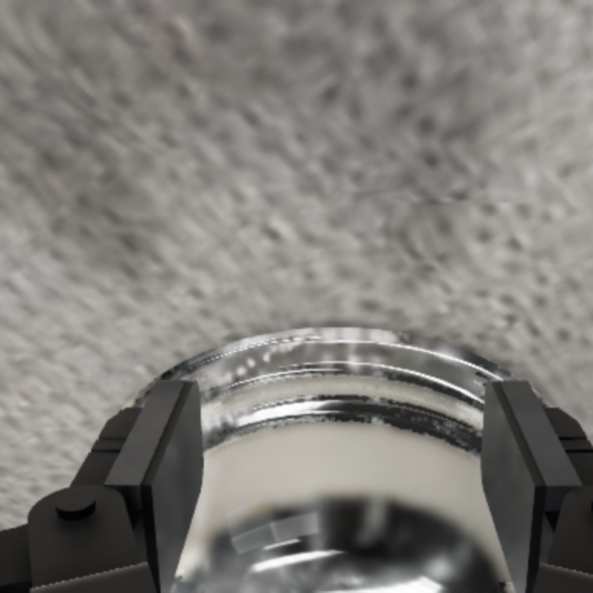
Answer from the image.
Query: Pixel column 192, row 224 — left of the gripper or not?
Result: Yes
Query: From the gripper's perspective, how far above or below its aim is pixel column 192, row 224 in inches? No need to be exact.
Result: To bring the jaws onto pixel column 192, row 224 vertically in the wrist view, the gripper should travel 1 in up.
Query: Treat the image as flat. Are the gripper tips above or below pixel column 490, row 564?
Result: The gripper tips appear above pixel column 490, row 564 in the image.
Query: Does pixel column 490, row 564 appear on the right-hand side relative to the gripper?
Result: Yes
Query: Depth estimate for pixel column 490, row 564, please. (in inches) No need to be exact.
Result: Judging by eye, pixel column 490, row 564 is 7 in from the camera.
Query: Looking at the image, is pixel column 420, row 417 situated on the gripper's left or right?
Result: In the photo, pixel column 420, row 417 is found to the right of the gripper.
